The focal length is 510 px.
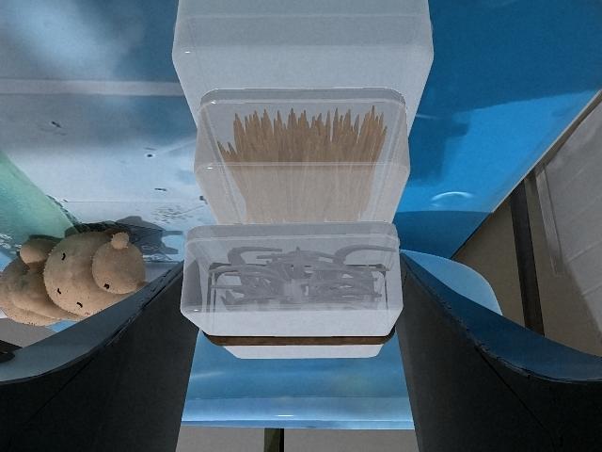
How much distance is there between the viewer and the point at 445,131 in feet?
0.630

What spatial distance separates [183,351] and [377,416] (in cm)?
11.5

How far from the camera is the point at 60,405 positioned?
7.1 centimetres

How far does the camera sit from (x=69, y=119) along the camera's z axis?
0.187 metres

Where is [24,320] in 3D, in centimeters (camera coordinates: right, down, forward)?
(-16.8, 5.7, 31.0)

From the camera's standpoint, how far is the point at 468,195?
242 mm

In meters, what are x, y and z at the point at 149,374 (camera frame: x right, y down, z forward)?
(-0.032, 0.031, 0.106)

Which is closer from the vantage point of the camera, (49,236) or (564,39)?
(564,39)

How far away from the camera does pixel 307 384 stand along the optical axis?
234mm

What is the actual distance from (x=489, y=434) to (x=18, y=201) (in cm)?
24.7

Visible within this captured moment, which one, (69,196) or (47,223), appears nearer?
(69,196)

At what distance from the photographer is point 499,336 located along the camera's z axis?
0.276 ft

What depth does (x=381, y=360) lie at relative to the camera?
0.794 feet

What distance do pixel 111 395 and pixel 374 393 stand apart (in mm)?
160

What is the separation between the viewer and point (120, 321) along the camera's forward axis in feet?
0.313

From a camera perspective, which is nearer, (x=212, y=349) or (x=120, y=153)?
(x=120, y=153)

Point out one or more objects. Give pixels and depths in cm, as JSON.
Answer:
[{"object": "translucent plastic box", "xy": [226, 259], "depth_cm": 12.6}, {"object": "brown band", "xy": [309, 340], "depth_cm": 15.3}]
